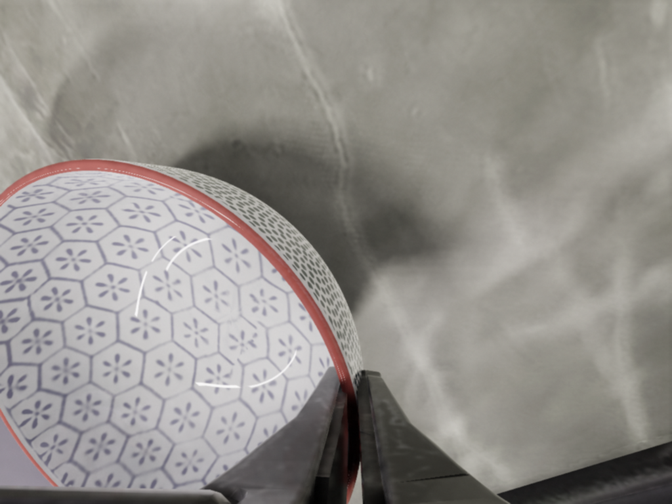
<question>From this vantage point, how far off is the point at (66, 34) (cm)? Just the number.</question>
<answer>17.3</answer>
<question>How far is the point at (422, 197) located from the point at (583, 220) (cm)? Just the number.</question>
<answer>4.1</answer>
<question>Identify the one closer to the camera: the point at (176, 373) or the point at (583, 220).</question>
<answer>point at (583, 220)</answer>
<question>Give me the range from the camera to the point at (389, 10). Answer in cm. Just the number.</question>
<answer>13.8</answer>
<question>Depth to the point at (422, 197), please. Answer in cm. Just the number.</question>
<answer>16.0</answer>
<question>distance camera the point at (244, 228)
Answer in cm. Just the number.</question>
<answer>11.9</answer>
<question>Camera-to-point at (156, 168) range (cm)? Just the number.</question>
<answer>12.7</answer>
